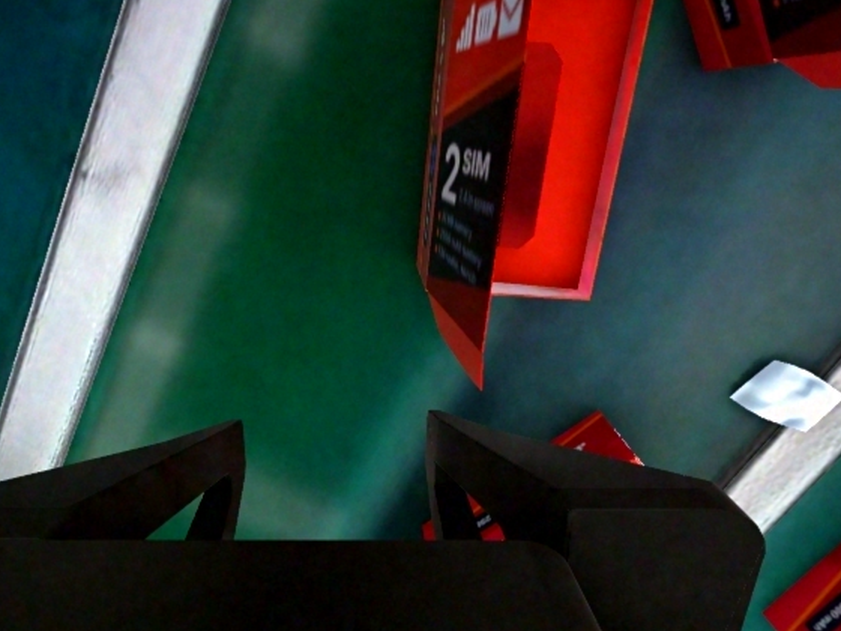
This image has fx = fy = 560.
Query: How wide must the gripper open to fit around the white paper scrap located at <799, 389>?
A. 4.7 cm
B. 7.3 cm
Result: A
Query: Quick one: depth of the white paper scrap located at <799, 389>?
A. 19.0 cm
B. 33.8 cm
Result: B
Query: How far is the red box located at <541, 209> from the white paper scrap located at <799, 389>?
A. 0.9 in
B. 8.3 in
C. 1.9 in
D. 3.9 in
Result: B
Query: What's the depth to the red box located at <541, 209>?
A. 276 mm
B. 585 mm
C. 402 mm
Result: A
